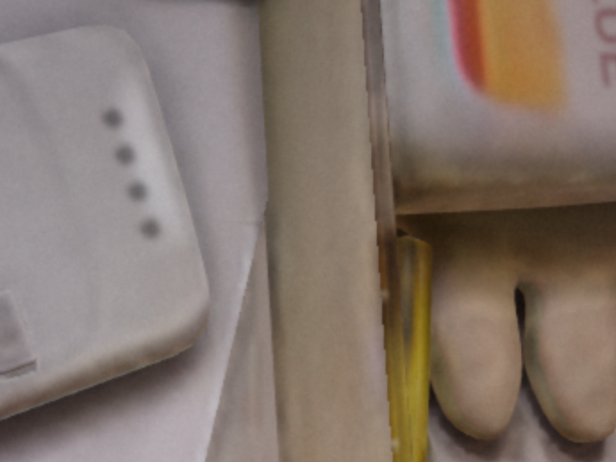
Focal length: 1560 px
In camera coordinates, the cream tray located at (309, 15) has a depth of 25.7cm.
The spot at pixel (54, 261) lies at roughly 23.5cm from the camera.
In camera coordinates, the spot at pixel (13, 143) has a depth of 23.5cm.
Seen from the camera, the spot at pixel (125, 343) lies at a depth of 23.9cm.
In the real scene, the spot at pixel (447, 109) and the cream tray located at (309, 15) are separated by 3.2cm, point to point.
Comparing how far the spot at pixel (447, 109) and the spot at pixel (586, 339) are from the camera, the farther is the spot at pixel (586, 339).
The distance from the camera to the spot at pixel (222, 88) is 27.1cm.
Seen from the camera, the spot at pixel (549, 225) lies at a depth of 28.4cm.
